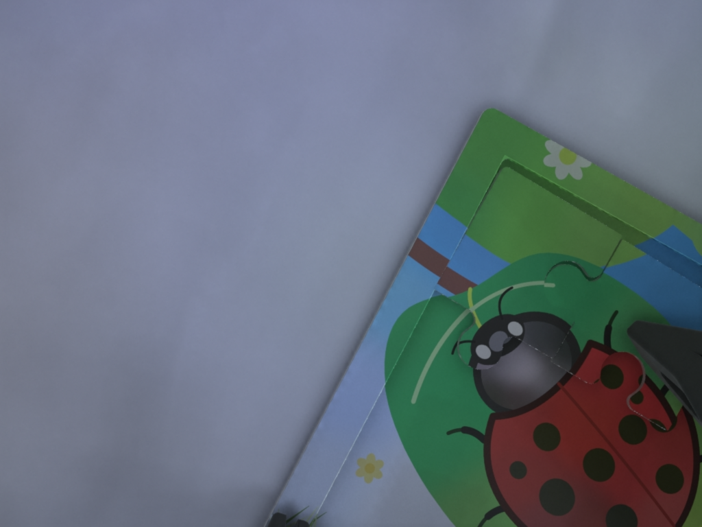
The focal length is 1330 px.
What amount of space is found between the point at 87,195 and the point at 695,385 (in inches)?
6.84

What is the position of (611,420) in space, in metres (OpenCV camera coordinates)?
(0.077, 0.046, 0.393)

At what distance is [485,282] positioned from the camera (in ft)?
1.262

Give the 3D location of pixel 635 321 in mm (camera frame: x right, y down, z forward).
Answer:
(81, 16, 378)

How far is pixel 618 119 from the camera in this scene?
15.53 inches

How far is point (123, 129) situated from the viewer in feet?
1.235

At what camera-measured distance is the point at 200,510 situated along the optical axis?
14.98 inches

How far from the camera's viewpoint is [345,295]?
0.385 metres

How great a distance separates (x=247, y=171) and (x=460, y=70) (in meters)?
0.069

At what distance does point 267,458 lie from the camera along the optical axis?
383mm

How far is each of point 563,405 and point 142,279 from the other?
128 millimetres

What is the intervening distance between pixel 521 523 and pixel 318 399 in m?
0.070

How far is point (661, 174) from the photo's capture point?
39.6 cm

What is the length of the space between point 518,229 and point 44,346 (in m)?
0.139

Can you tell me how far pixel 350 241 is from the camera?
385 mm

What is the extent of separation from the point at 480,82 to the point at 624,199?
0.054m

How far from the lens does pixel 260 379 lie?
382mm

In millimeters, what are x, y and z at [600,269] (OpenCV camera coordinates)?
(73, 2, 389)
